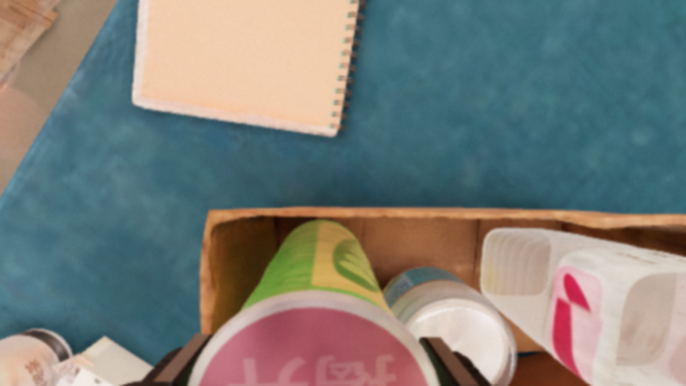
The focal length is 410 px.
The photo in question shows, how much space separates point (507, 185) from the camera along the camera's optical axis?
1.045 ft

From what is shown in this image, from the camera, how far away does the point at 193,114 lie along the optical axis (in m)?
0.308

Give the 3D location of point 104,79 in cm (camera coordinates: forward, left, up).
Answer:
(30.6, 17.5, 8.2)

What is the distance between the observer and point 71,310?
31.1 centimetres

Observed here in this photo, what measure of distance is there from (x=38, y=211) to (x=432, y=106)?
1.013 ft

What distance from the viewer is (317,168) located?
31.3 centimetres

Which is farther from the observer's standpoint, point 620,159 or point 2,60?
point 2,60

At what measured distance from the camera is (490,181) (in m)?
0.318

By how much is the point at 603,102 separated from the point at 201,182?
30.2cm

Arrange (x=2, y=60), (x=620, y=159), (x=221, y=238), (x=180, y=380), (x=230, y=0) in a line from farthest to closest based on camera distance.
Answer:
(x=2, y=60) → (x=620, y=159) → (x=230, y=0) → (x=221, y=238) → (x=180, y=380)

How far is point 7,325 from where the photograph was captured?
310 millimetres

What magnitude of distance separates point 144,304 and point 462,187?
0.263 metres

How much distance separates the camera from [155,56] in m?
0.298

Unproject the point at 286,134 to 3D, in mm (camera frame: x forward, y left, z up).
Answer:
(312, 42, 42)

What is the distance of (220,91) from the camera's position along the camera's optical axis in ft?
0.984

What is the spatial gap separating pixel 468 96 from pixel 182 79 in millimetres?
206

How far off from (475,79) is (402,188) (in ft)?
0.307

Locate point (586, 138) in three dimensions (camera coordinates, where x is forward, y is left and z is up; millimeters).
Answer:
(319, -179, 38)

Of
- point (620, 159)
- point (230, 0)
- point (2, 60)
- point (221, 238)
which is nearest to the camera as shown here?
point (221, 238)

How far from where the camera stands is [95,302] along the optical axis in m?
0.311

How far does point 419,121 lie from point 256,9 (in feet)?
0.455
